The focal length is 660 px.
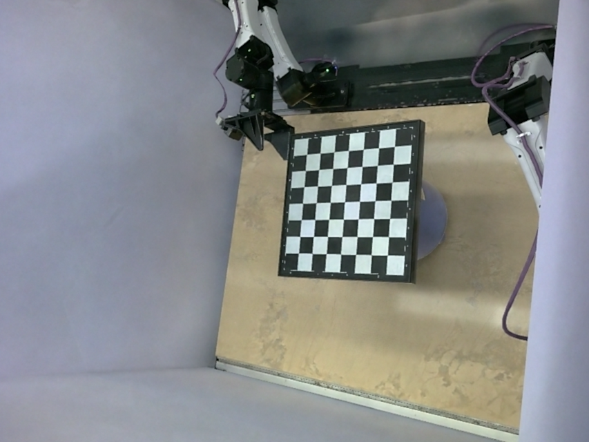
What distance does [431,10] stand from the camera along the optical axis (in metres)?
1.616

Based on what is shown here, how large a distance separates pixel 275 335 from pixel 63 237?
60.6 centimetres

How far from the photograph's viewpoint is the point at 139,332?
67.12 inches

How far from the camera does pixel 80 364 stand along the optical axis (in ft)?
5.148

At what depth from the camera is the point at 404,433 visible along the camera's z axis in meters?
1.355

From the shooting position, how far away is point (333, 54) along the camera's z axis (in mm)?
1780

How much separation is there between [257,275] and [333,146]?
58.6cm

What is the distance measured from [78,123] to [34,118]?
0.368ft

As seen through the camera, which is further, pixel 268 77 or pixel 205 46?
pixel 205 46

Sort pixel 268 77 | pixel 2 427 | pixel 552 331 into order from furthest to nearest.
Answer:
pixel 268 77, pixel 2 427, pixel 552 331

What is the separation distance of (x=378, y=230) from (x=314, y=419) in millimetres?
431

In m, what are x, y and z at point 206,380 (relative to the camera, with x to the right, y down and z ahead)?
(-0.225, 0.410, 1.680)

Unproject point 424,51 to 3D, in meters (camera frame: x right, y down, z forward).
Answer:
(0.319, -0.417, 1.611)

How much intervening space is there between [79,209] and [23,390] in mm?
440

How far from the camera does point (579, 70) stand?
1.813 ft

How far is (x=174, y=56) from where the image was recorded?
5.804 ft

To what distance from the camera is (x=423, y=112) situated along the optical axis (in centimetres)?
159.4

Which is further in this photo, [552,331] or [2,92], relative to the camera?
[2,92]

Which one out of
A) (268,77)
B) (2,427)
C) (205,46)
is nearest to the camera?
(2,427)

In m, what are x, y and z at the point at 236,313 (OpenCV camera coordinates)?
(-0.165, 0.263, 1.859)

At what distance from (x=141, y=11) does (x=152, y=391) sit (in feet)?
3.104

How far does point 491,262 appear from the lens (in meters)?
1.435

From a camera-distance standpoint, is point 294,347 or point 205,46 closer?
point 294,347
